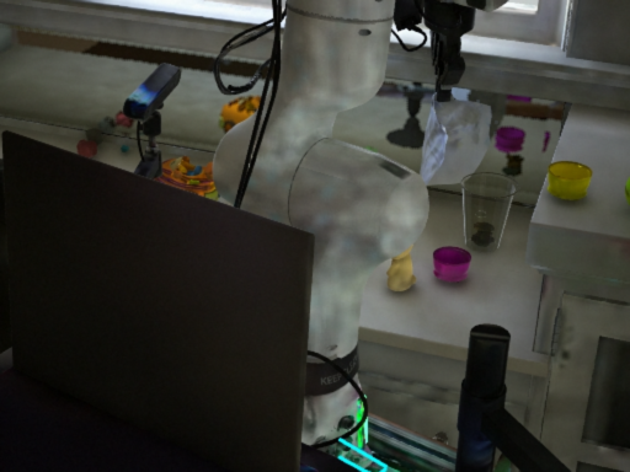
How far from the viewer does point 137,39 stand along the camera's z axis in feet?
6.82

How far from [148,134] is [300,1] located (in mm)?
591

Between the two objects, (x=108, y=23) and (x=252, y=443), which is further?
(x=108, y=23)

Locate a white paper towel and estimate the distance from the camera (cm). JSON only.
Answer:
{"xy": [465, 139], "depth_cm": 189.0}

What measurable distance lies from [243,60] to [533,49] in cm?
50.8

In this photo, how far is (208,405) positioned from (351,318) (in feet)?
1.04

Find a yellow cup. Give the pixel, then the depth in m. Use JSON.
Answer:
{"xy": [571, 187], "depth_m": 1.534}

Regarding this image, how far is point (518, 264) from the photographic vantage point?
1831 mm

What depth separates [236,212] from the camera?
0.93 meters

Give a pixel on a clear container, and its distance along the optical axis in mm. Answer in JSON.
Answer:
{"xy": [481, 223], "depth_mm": 1829}

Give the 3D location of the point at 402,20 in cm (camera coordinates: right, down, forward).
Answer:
(12.6, -31.0, 166.2)

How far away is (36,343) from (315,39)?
1.327ft

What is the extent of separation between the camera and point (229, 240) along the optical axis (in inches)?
37.10

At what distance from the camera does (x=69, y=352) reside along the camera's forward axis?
1096mm

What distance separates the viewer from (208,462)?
103.4cm

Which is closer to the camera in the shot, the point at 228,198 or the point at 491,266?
the point at 228,198

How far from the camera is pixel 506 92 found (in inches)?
74.94

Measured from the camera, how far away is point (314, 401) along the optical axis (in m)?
1.31

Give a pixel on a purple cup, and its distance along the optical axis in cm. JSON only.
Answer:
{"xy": [448, 264], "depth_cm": 175.0}

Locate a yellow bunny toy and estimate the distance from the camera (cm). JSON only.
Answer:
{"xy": [401, 277], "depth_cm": 173.4}

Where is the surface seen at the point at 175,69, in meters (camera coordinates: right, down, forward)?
(-0.207, -0.247, 1.719)

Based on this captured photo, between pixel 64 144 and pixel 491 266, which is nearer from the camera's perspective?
pixel 491 266
